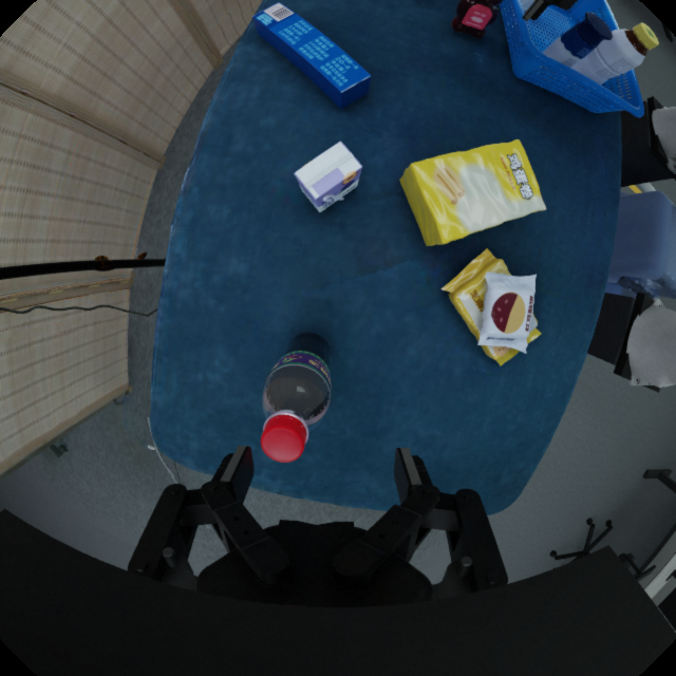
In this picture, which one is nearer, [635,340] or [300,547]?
[300,547]

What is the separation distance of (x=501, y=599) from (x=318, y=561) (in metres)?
0.091

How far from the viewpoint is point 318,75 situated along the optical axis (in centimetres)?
30.8

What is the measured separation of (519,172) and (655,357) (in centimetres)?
42.3

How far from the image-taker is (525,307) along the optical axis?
354 millimetres

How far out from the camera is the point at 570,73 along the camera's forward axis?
23.3cm

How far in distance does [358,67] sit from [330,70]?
3.7 cm

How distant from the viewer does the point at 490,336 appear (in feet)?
1.217

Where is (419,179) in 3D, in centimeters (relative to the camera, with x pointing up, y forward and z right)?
(17.5, 30.6, 9.0)

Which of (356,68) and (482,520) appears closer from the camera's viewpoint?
(482,520)

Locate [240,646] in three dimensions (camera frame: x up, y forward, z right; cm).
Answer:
(-2.9, 1.8, -0.9)

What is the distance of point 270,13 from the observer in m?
0.266

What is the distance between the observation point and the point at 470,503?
11.7 centimetres

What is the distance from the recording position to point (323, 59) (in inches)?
11.47

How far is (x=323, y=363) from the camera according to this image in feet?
1.010

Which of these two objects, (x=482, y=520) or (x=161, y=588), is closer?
(x=161, y=588)

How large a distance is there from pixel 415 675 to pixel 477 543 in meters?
0.104

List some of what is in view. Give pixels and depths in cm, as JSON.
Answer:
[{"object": "bread snack", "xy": [512, 296], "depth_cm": 35.0}, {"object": "yellow snack box", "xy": [506, 179], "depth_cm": 30.5}, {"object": "long blue box", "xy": [317, 54], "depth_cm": 28.9}]
